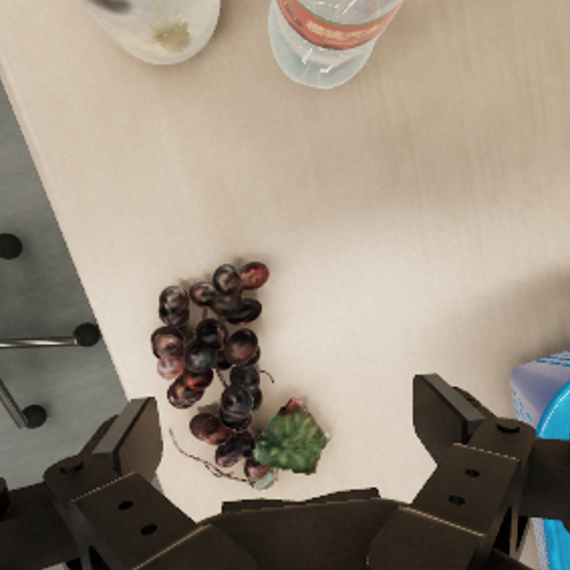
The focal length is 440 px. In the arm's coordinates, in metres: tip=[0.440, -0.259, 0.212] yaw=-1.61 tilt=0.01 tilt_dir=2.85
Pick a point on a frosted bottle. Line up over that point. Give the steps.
Frosted bottle: at (160, 11)
Going straight down, the gripper lands at: (276, 309)
Error right in the picture ≈ -0.042 m
Error up in the picture ≈ 0.154 m
Picture right, in the arm's axes = (cos(yaw), sin(yaw)) = (cos(-1.61), sin(-1.61)) = (-0.039, -0.999)
Picture up, in the arm's axes = (-sin(yaw), cos(yaw)) = (0.999, -0.039)
Move = error right · picture right + error up · picture up = -0.042 · (-0.039, -0.999) + 0.154 · (0.999, -0.039) = (0.155, 0.036) m
New position = tip + move = (0.440, -0.259) + (0.155, 0.036) = (0.595, -0.223) m
Length of the move = √(0.155² + 0.036²) = 0.159 m
Lined up already (within 0.02 m)? 0.159 ≥ 0.02, so no
